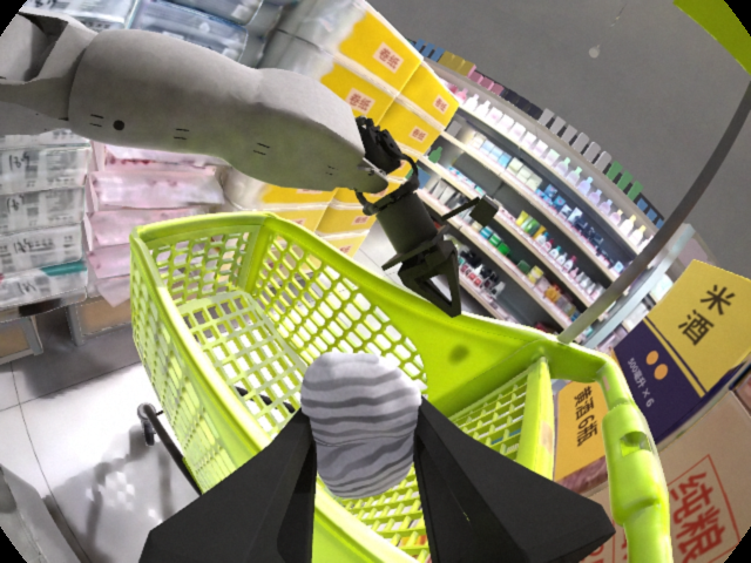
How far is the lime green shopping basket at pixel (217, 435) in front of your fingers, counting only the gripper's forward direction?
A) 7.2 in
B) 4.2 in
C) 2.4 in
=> C) 2.4 in
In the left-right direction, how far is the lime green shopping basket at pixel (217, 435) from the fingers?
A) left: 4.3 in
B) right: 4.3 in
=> A) left: 4.3 in
